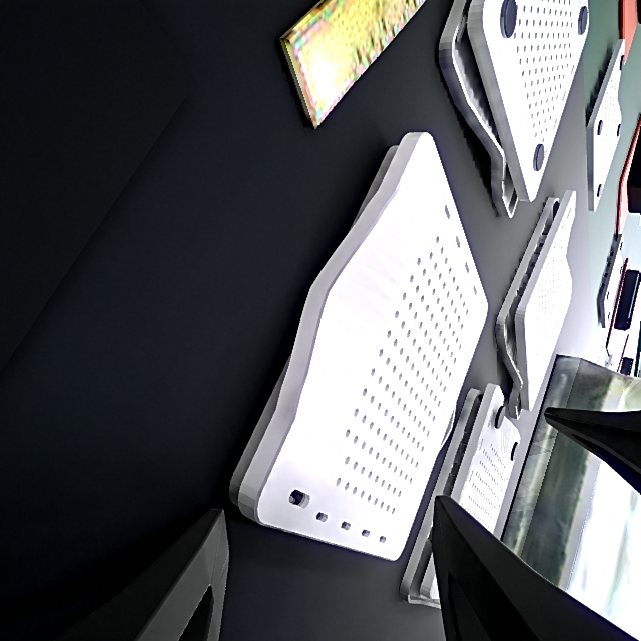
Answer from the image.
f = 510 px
Q1. How much further from the camera does the white tv box cover @ (602, 116) appear to be than the white perforated cover @ (512, 63)? Reply in plain English.
A1. From the camera, the white tv box cover @ (602, 116) is more distant than the white perforated cover @ (512, 63) by 0.232 m.

Q2. Which one's nearer, pixel (531, 72) or the yellow utility knife @ (349, 44)? Reply in plain English.
A2. Between pixel (531, 72) and the yellow utility knife @ (349, 44), the one closer to the camera is the yellow utility knife @ (349, 44).

Q3. Estimate the depth separation of pixel (287, 205) relative to pixel (157, 154). Reply in plain English.
A3. Taking pixel (157, 154) as the reference, pixel (287, 205) is farther away by 0.029 m.

Q4. Of pixel (387, 94) and pixel (592, 569), which is a longer way from the camera? Reply in plain English.
A4. Between pixel (387, 94) and pixel (592, 569), the greater distance from the camera belongs to pixel (592, 569).

Q5. What is the distance between the white perforated cover @ (512, 63) and the white tv box cover @ (602, 116), measured point to point? Reply in plain English.
A5. A string stretched from the white perforated cover @ (512, 63) to the white tv box cover @ (602, 116) would measure 0.290 m.

